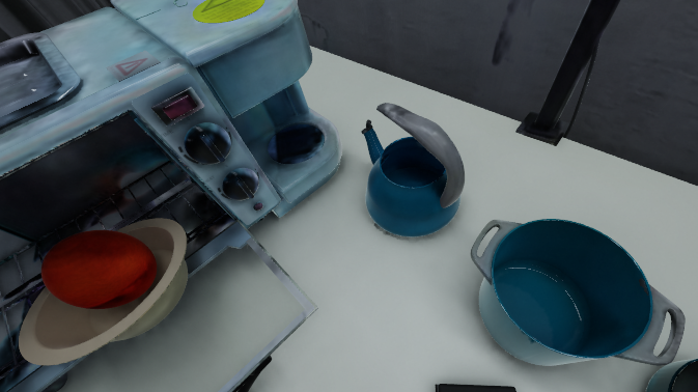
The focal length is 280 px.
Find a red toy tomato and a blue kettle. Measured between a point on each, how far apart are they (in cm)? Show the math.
Red toy tomato: at (95, 274), depth ≈ 22.4 cm
Blue kettle: at (403, 201), depth ≈ 30.1 cm
Gap across the image ≈ 26.5 cm
Depth gap = 30.1 − 22.4 = 7.7 cm
Total distance = √(gap across the image² + depth gap²) = √(26.5² + 7.7²) = 27.6 cm
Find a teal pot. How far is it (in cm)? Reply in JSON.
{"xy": [581, 295], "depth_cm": 28.0}
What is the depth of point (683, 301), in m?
0.28
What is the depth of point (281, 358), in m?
0.28
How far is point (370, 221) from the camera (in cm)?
36.0
